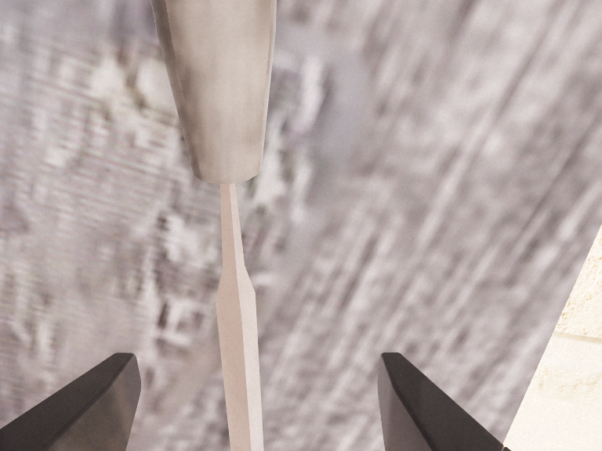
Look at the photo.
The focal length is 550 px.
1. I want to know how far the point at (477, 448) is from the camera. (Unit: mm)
78 mm
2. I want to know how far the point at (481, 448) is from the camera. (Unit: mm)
78 mm
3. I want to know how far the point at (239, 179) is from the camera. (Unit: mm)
90 mm
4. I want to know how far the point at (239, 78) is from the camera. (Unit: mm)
80 mm
